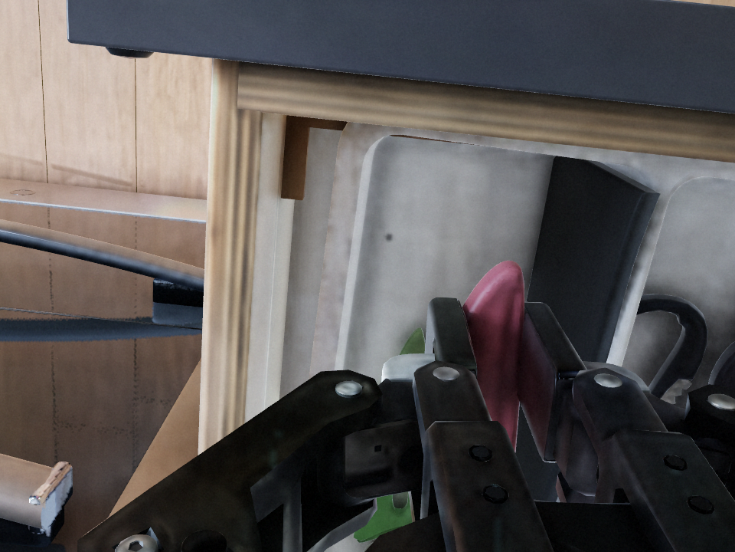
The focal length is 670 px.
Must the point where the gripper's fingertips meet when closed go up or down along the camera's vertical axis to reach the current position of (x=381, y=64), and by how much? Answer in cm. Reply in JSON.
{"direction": "up", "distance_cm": 5.7}

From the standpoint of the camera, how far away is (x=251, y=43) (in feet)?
0.421

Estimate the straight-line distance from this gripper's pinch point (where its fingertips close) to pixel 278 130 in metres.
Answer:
0.080

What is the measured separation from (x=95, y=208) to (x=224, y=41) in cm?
80.6

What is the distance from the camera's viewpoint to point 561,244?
23.5 centimetres

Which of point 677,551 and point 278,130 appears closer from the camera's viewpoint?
point 677,551

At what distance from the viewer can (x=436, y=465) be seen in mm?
94

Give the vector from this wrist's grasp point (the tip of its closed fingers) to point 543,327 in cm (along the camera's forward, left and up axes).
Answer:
(-2.0, -1.0, 0.4)

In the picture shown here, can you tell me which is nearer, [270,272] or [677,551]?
[677,551]

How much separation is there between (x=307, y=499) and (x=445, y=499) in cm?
4.5

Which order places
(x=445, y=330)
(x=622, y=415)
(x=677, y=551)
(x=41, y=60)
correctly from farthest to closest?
1. (x=41, y=60)
2. (x=445, y=330)
3. (x=622, y=415)
4. (x=677, y=551)

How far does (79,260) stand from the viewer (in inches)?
26.03

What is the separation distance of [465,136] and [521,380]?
75mm

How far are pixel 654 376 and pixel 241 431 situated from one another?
0.696 feet

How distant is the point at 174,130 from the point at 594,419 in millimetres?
951

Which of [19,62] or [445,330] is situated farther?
[19,62]

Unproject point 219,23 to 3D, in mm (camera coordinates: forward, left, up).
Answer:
(127, 29, 49)

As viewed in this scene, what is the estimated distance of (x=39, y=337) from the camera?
1.594 feet

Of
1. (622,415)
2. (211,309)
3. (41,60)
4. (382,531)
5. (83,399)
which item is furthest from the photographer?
(41,60)

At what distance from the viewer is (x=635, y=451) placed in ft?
0.320

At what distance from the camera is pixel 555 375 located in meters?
0.134

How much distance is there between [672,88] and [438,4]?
0.157 ft

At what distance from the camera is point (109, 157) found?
988mm

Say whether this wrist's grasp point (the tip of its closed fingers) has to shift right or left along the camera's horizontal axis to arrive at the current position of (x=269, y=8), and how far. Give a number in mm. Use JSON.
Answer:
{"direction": "left", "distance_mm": 48}

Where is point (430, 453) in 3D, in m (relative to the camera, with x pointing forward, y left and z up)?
(0.099, -0.009, -0.026)

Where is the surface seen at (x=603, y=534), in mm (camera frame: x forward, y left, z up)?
(89, -31, -34)

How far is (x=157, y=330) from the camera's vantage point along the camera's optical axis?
522 mm
